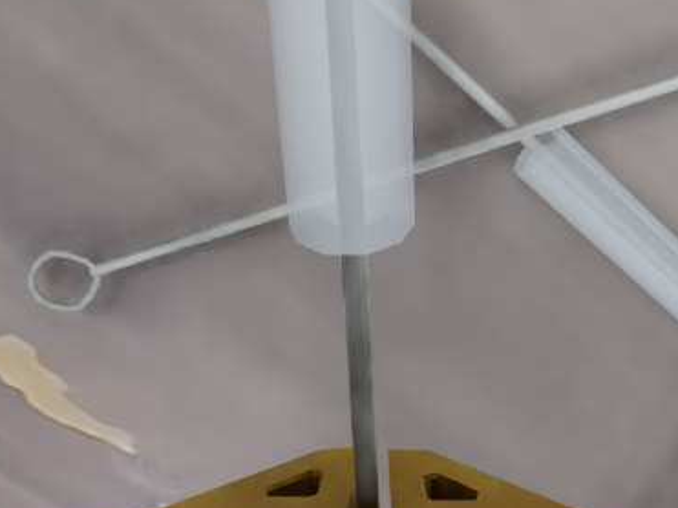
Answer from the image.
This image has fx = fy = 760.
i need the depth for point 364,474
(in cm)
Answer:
~7.6 centimetres
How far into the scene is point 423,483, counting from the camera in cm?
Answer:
~7.9 centimetres
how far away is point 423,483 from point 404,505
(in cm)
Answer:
~0.6 centimetres
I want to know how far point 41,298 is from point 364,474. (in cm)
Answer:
~8.9 centimetres
